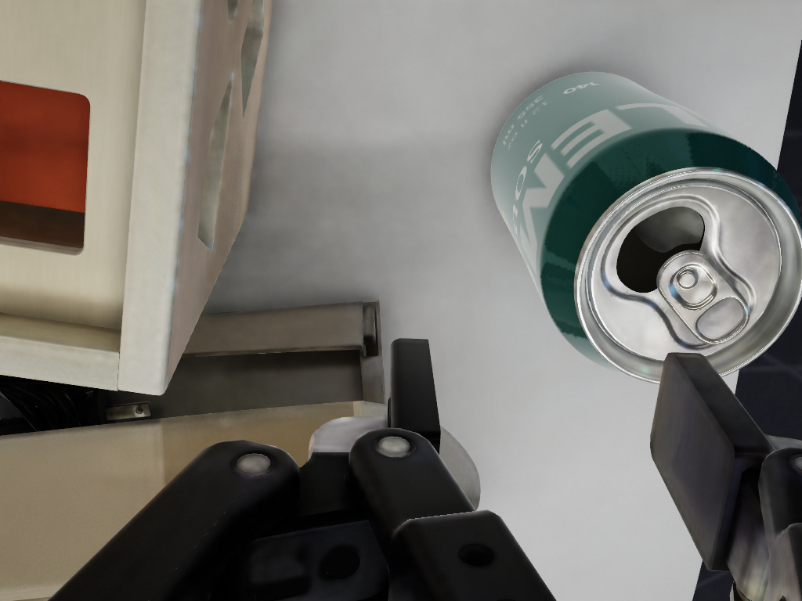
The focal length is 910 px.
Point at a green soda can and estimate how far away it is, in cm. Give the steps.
Pixel: (703, 209)
Edge pixels: (574, 348), (707, 120)
Size in pixels = √((707 − 574)² + (348 − 120)²) = 264 px
Actual size ≈ 6.4 cm
Distance from the camera = focal length × actual size ÷ size in pixels = 910 × 6.4 ÷ 264 = 22.1 cm
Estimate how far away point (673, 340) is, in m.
0.221
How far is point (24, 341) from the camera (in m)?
0.190
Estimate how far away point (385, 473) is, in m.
0.115
